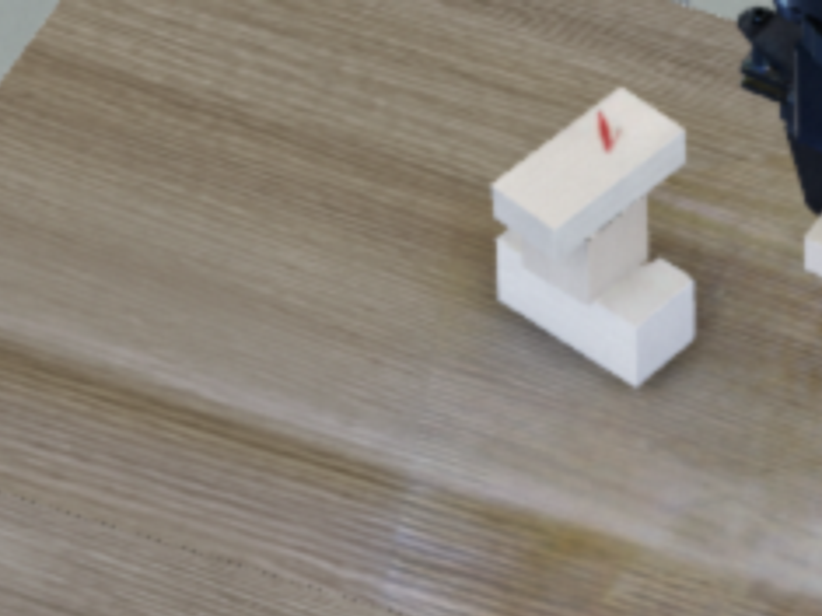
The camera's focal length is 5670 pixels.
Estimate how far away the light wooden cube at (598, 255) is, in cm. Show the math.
Actual span: about 3.6 cm
Endpoints: (542, 276), (646, 238)
Span in the image = sqrt((646 - 542)^2 + (276 - 238)^2) = 111 px
Distance = focal length * actual span / span in the image = 5670 * 3.6 / 111 = 183.9 cm
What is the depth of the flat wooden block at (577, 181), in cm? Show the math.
Actual span: about 6.2 cm
Endpoints: (514, 230), (663, 115)
Span in the image = sqrt((663 - 514)^2 + (230 - 115)^2) = 188 px
Distance = focal length * actual span / span in the image = 5670 * 6.2 / 188 = 187.0 cm
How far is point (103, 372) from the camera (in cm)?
186.5
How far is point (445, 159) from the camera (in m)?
1.927
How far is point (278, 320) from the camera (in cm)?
187.9
